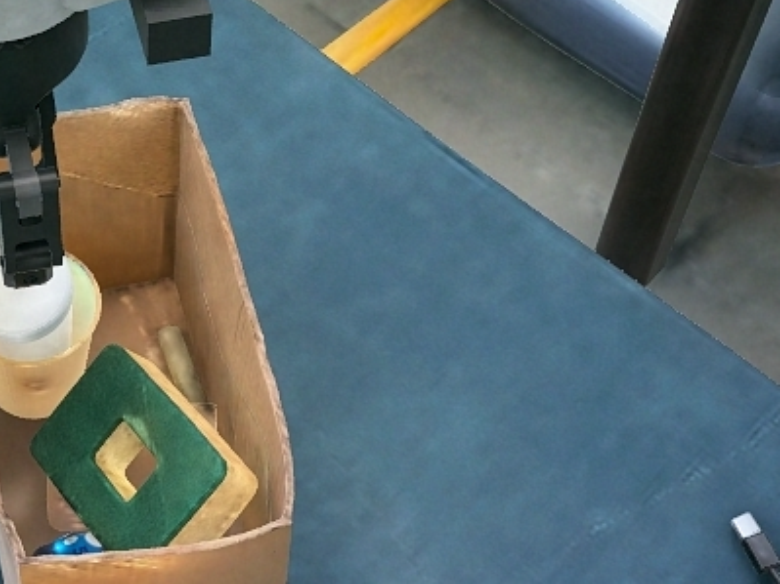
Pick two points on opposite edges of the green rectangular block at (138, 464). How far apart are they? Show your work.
Real size ≈ 7.6 cm
Endpoints: (80, 519), (197, 410)
Size in pixels = sqrt((197 - 80)^2 + (519 - 410)^2) = 160 px
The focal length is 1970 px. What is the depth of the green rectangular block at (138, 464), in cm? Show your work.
Distance = focal length * real size / size in pixels = 1970 * 7.6 / 160 = 93.6 cm
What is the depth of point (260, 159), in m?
1.15
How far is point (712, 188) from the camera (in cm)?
206.6
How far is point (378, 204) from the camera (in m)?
1.14
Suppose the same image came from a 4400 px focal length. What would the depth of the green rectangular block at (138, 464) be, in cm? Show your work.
Distance = focal length * real size / size in pixels = 4400 * 7.6 / 160 = 209.0 cm
